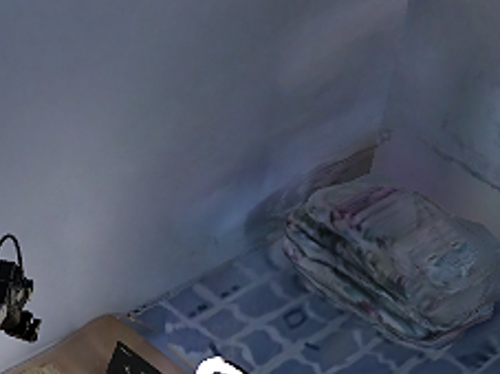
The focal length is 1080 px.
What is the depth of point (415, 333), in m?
3.22
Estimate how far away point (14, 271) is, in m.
2.54
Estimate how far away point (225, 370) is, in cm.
246.6
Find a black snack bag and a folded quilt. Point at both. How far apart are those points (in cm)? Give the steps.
Black snack bag: pixel (128, 366), depth: about 293.3 cm
Folded quilt: pixel (397, 280), depth: about 319.2 cm
Gap across the image: about 80.6 cm
Depth gap = 319.2 - 293.3 = 25.9 cm
Straight-line distance = sqrt(gap across the image^2 + depth gap^2) = sqrt(80.6^2 + 25.9^2) = 84.7 cm
